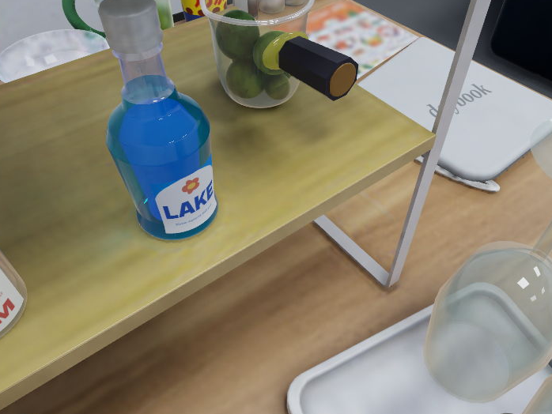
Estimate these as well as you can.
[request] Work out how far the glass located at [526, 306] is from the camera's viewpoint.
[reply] Maybe 10in.
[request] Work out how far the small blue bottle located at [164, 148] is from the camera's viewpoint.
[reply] Maybe 7in.
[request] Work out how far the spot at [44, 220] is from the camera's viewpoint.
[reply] Maybe 9in.
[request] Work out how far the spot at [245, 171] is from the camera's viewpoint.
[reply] Maybe 10in.
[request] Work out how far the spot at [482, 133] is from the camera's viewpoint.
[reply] Maybe 20in.
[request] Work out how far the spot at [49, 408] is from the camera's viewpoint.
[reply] Maybe 13in.
